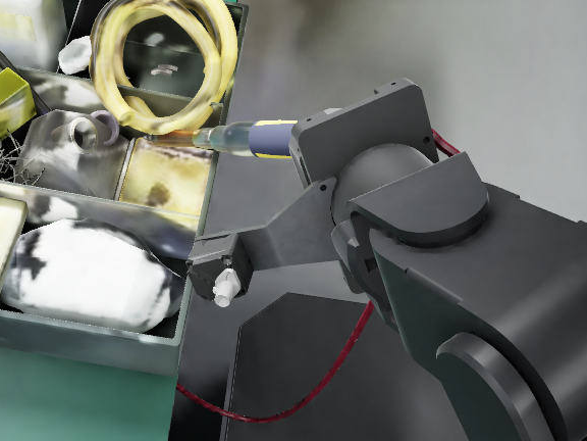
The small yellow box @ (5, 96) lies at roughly 490 mm from the camera.
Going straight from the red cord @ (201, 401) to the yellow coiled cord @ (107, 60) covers 397 mm.
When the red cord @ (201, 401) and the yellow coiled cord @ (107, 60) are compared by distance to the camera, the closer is the yellow coiled cord.
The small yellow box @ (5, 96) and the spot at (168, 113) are 116 mm apart.
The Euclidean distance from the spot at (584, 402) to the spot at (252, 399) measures 768 mm.
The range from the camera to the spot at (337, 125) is 349 mm.
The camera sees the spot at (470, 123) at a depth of 1582 mm.
